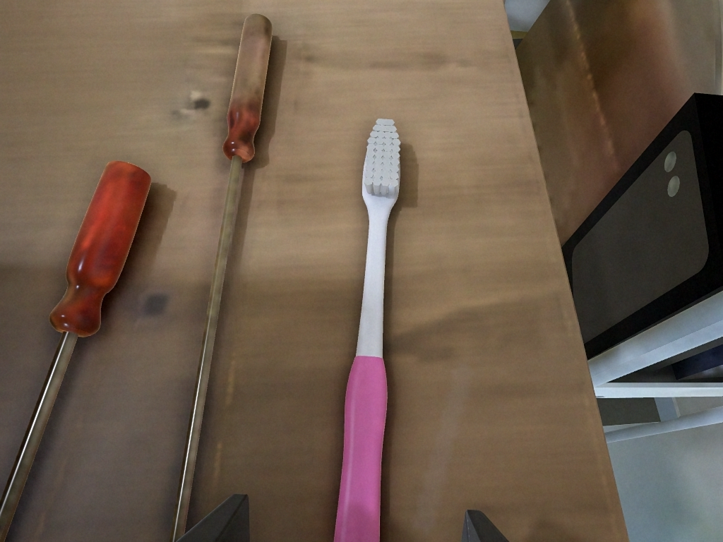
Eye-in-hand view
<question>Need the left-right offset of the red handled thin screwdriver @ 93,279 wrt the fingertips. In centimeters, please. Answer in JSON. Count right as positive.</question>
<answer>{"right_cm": -8.0}</answer>
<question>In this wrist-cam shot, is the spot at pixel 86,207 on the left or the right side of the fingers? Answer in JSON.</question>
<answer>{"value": "left"}</answer>
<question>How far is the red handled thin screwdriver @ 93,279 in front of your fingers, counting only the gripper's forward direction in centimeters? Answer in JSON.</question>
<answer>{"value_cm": 5.8}</answer>
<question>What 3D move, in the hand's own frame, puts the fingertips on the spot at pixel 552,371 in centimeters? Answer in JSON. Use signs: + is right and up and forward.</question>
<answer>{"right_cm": 5.6, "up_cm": 0.4, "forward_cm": 5.8}</answer>
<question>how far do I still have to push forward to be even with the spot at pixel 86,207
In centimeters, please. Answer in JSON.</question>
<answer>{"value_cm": 8.8}</answer>
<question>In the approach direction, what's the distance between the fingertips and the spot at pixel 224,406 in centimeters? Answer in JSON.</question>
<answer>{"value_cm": 4.7}</answer>
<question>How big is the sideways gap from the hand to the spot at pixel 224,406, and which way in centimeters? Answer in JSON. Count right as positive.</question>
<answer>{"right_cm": -4.0}</answer>
